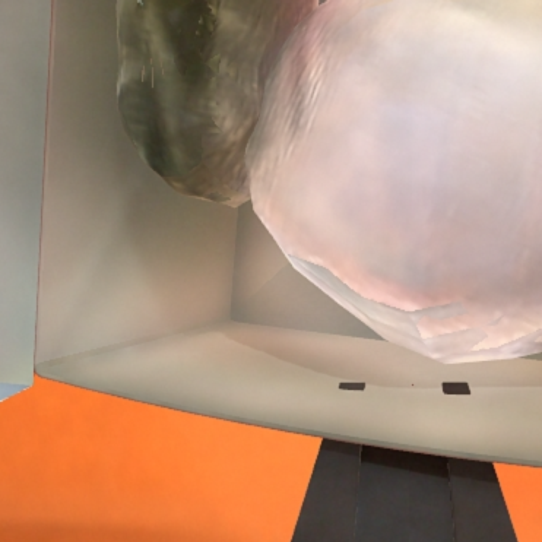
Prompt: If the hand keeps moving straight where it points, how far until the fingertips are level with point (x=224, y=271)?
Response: That'd be 4.7 centimetres.

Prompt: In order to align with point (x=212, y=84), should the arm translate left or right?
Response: Easy: left.

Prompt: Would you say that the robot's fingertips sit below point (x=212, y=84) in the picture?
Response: Yes.

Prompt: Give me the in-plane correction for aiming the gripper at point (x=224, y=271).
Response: Approximately 3.9 centimetres to the left and 1.6 centimetres up.

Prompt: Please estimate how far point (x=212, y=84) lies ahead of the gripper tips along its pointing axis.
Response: Around 1.5 centimetres forward.

